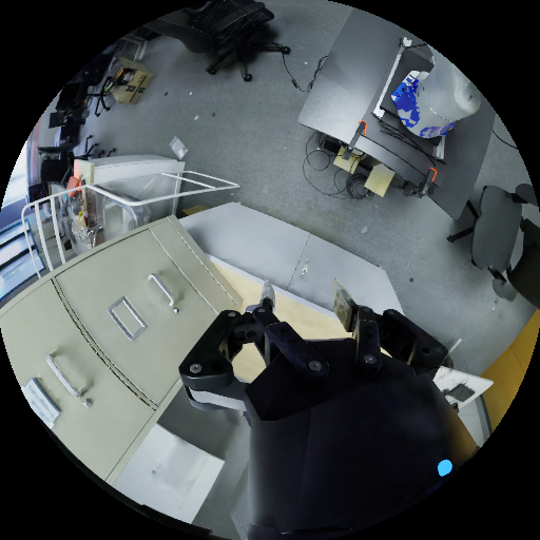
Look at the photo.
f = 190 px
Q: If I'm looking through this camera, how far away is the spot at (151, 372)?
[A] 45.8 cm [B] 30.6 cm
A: B
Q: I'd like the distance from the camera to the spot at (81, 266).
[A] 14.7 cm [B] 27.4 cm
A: B
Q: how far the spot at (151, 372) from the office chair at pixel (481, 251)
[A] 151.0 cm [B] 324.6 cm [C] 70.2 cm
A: A
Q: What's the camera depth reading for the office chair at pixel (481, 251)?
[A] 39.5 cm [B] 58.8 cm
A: B
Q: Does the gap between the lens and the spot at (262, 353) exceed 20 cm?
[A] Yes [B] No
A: B
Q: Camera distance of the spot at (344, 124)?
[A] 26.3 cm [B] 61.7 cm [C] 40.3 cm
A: C
